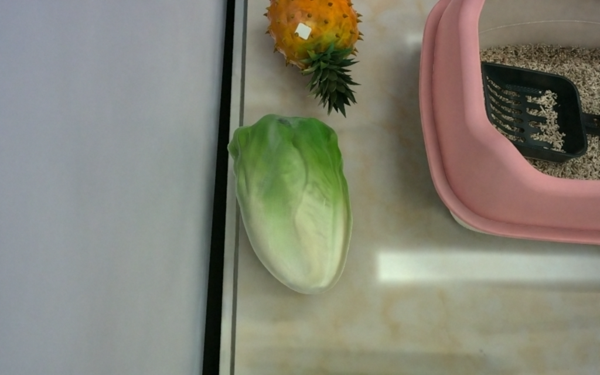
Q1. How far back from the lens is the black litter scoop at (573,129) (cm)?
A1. 69.7cm

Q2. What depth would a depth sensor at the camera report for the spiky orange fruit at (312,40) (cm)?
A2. 68.3cm

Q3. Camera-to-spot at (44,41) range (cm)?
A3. 23.0cm

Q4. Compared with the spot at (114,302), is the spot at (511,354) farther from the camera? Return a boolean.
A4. true

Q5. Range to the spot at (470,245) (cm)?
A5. 68.7cm

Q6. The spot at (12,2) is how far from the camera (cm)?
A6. 20.3cm

